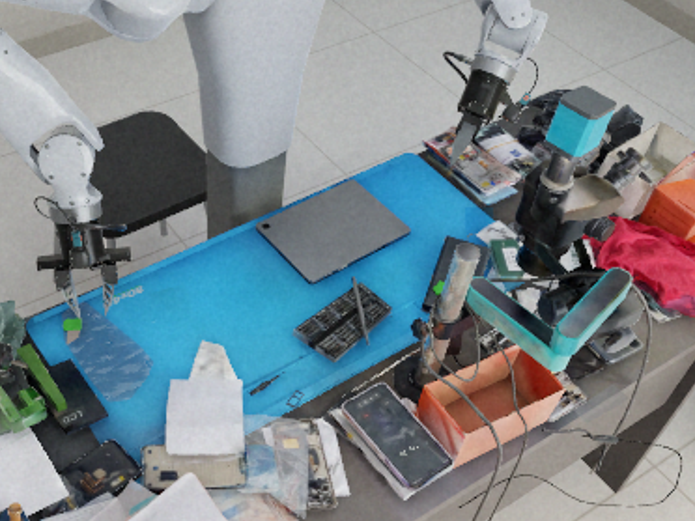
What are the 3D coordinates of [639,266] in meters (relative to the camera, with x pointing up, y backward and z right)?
(-0.010, -1.524, 0.490)

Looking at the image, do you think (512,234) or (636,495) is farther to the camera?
(636,495)

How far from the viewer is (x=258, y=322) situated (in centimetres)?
139.7

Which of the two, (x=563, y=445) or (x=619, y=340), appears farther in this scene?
(x=563, y=445)

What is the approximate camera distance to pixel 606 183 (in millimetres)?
1294

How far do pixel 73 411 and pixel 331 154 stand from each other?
184.7 cm

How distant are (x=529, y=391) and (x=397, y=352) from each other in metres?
0.209

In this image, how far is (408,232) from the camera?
61.71 inches

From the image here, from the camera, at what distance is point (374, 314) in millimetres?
1417

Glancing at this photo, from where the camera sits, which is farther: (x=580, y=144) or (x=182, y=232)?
(x=182, y=232)

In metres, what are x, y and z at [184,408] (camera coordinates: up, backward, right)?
(-0.218, -1.255, -0.241)

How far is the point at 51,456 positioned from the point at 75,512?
107 mm

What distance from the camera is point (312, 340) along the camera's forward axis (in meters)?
1.364

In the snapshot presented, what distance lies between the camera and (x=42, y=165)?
46.71 inches

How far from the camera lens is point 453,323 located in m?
1.223

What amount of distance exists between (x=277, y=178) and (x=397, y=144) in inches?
57.84

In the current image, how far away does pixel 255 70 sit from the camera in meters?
1.353

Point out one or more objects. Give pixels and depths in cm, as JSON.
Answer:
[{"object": "blue repair mat", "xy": [219, 299], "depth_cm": 141.9}, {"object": "green clamp holder", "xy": [10, 393], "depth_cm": 121.7}, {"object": "white paper", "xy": [184, 506], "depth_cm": 110.9}, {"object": "whitish flat sheet", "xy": [210, 368], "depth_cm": 131.6}]
